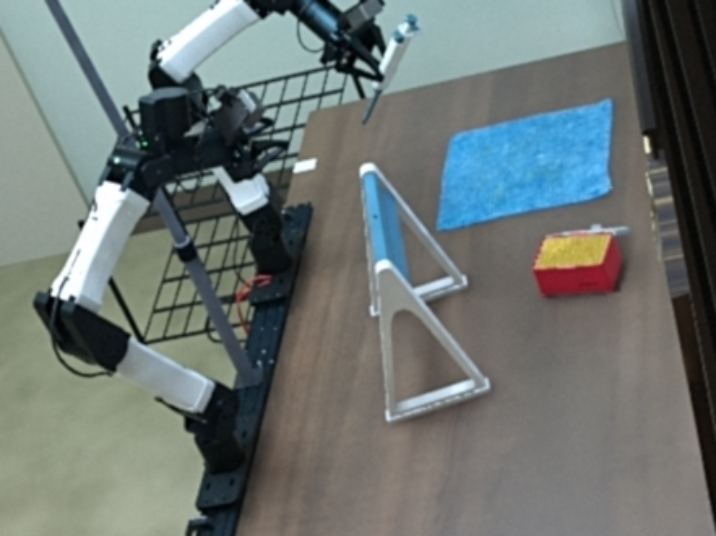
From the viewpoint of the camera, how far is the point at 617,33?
4784mm

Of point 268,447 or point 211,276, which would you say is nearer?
point 268,447

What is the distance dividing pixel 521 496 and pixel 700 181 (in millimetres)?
528

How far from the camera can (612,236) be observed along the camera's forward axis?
3240 mm

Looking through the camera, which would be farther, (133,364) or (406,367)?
(406,367)

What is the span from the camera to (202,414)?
3.056m

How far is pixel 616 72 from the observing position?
3739 millimetres

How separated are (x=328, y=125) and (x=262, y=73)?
3.542ft

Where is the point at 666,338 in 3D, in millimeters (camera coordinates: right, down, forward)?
(471, 108, 3086)

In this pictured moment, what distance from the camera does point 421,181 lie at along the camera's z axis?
3667 millimetres

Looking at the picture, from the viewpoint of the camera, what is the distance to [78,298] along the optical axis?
9.342 ft

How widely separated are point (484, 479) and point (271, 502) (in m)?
0.343

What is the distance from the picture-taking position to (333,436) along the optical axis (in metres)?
3.169

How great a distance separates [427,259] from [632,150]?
0.408 metres

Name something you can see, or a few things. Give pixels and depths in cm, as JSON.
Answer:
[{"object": "blue cloth", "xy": [570, 169], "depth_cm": 353.0}]

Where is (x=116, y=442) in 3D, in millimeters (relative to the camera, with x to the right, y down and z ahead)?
(-551, 398, 4629)

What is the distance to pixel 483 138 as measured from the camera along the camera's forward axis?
12.153 ft

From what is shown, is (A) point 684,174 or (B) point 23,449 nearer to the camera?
(A) point 684,174
